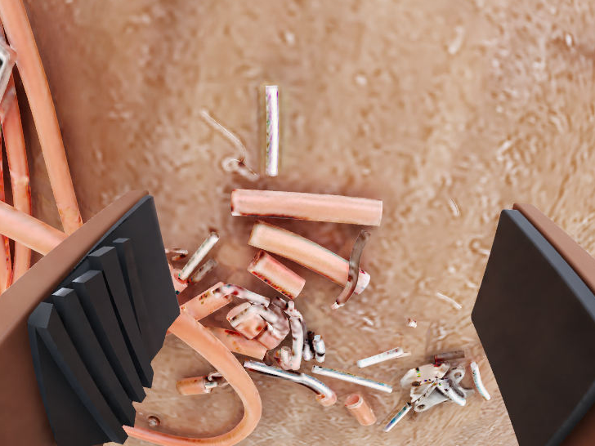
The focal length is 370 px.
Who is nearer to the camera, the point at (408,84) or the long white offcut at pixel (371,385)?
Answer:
point at (408,84)
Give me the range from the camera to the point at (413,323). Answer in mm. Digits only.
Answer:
122
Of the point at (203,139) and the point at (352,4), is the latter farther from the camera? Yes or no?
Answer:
no
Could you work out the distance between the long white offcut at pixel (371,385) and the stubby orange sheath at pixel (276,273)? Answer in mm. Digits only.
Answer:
69
